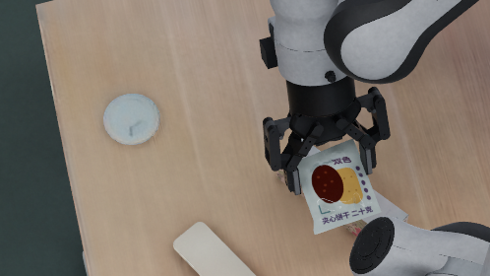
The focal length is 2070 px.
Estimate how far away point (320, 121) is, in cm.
234.0
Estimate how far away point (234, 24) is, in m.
2.72
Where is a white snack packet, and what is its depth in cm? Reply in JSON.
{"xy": [333, 204], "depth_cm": 238.9}
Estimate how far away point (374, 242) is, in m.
2.25
